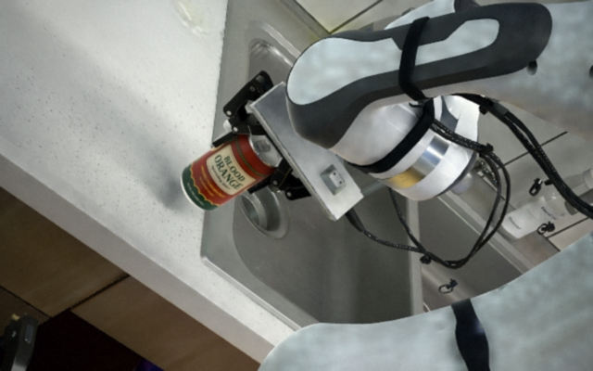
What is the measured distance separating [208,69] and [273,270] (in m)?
0.314

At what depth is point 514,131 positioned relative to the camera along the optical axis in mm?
912

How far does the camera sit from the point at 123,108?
133.9cm

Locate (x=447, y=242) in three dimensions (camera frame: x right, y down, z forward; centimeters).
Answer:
(24.6, 9.3, 197.0)

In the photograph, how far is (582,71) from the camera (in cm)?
85.0

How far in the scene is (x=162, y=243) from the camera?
128.4 cm

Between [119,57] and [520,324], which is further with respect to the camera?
[119,57]

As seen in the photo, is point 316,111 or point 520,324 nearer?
point 520,324

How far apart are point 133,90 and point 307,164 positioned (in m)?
0.334

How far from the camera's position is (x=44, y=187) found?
3.883 ft

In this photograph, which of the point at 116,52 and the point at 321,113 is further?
the point at 116,52

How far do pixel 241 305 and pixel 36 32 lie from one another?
0.371m

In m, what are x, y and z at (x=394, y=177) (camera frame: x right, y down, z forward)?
(0.084, -0.007, 1.033)

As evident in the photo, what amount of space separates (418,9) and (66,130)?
39.6 centimetres

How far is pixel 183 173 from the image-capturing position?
1.300 meters

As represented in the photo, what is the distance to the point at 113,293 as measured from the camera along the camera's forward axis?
1354 mm

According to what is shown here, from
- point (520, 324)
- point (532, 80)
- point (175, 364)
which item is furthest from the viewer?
point (175, 364)

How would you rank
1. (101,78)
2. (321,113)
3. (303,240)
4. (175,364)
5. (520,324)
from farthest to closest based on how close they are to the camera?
(303,240) → (175,364) → (101,78) → (321,113) → (520,324)

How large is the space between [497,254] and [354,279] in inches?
13.19

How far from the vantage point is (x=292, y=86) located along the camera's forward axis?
100.5 cm

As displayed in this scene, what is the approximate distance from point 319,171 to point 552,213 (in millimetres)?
937

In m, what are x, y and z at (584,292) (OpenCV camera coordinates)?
(0.162, 0.060, 0.676)

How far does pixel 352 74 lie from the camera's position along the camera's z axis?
964mm
